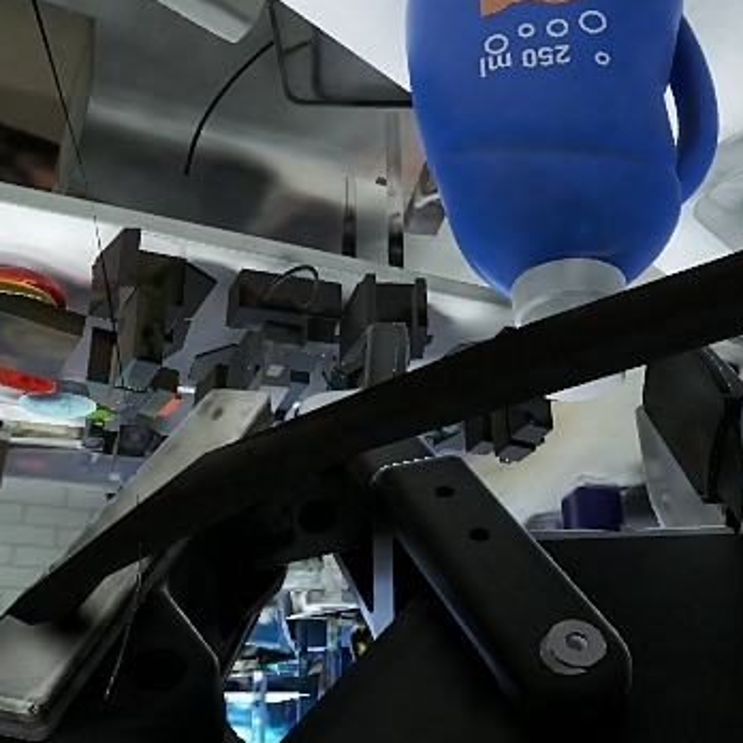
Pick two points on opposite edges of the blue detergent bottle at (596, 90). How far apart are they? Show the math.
Physical size ≈ 6.9 cm
Edge pixels: (418, 126), (708, 68)
Size in the image = √((708 - 418)² + (126 - 68)²) = 296 px
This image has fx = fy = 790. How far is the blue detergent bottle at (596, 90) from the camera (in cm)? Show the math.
Distance from the camera = focal length · physical size / size in the image = 790 · 6.9 / 296 = 18.4 cm
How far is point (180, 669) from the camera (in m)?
0.079
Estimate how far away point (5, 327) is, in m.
0.799
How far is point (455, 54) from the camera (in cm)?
18.3
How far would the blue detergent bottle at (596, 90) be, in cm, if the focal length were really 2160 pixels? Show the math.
Distance from the camera = focal length · physical size / size in the image = 2160 · 6.9 / 296 = 50.4 cm
